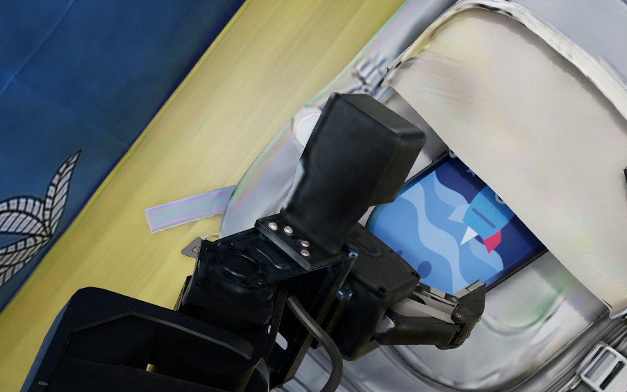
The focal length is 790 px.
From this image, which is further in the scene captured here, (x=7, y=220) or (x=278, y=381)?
(x=7, y=220)

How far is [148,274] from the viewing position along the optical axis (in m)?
0.694

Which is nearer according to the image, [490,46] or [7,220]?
[490,46]

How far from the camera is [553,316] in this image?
62.1 cm

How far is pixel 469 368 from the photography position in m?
0.622

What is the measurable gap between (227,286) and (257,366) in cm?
4.0

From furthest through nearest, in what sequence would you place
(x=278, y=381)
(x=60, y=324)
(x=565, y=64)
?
(x=565, y=64) → (x=278, y=381) → (x=60, y=324)

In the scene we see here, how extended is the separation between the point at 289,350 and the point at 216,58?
1.164 ft

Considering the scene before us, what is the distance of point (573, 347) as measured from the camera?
612 millimetres

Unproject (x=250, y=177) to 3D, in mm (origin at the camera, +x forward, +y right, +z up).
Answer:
(664, -53, 16)

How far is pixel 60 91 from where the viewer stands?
0.558 metres

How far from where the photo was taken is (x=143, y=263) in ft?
2.282

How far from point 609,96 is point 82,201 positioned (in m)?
0.459

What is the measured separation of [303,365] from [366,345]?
6.58 inches

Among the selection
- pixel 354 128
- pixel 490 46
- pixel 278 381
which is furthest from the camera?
pixel 490 46

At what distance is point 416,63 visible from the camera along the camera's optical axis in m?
0.569

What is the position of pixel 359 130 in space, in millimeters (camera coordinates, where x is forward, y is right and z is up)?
(383, 22, 32)

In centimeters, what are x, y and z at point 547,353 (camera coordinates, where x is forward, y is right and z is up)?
(61.8, 18.5, -12.4)

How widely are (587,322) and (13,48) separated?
46.1 centimetres

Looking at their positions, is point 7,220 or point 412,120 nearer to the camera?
point 7,220

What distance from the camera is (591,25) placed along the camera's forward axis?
0.574 metres

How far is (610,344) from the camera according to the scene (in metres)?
0.614

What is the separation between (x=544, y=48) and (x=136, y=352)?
31.4 centimetres
